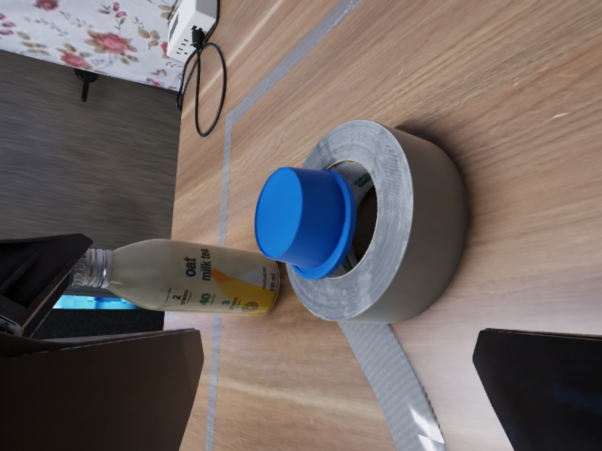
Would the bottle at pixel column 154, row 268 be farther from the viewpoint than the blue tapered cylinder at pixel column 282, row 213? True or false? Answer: true
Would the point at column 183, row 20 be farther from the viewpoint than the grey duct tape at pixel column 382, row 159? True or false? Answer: true
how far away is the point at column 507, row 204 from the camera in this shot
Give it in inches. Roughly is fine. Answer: roughly 10 inches
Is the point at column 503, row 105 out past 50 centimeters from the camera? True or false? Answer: false
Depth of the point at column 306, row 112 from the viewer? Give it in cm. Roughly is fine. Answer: roughly 44 centimeters
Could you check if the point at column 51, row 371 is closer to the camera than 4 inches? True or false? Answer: true
